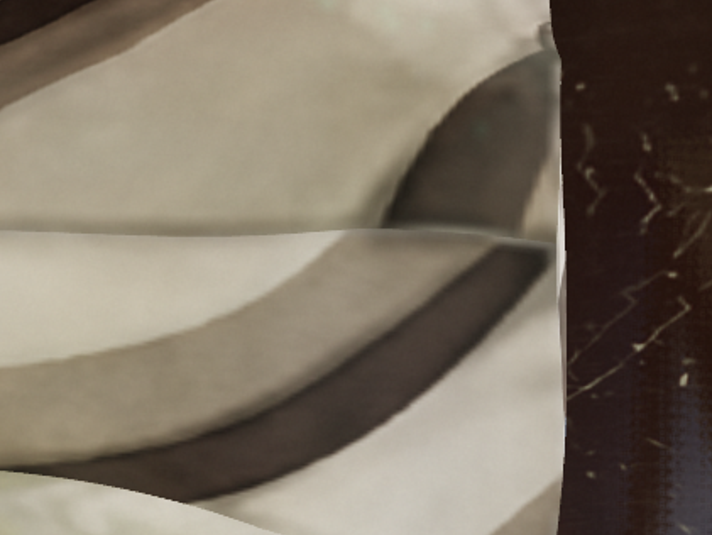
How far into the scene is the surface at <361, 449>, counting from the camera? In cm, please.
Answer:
7.8 cm, roughly.
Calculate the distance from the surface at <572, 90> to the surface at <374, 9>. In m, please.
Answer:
roughly 0.117 m
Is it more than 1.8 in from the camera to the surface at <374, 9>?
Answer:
Yes
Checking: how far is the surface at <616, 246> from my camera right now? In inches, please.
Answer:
8.8 in, roughly.
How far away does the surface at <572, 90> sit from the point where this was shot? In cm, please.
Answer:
Roughly 20.0 cm from the viewpoint.
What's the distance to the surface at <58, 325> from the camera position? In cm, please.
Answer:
7.2 cm.
